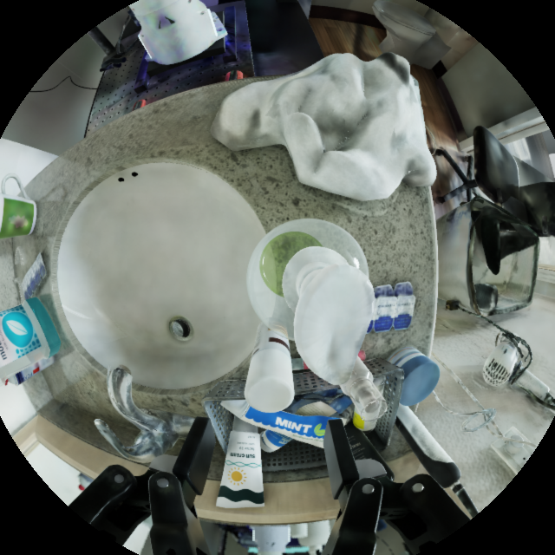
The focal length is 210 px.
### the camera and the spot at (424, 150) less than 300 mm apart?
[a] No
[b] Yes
[b] Yes

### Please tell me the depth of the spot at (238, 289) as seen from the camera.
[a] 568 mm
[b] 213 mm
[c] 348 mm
[c] 348 mm

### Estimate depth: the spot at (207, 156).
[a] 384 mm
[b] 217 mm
[b] 217 mm

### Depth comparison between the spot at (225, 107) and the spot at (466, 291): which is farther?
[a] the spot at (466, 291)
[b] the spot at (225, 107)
[a] the spot at (466, 291)

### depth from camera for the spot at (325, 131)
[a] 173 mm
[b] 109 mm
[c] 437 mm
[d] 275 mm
[a] 173 mm

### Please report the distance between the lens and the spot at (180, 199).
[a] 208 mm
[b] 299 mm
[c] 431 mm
[b] 299 mm

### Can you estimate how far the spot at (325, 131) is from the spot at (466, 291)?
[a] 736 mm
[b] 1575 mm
[a] 736 mm

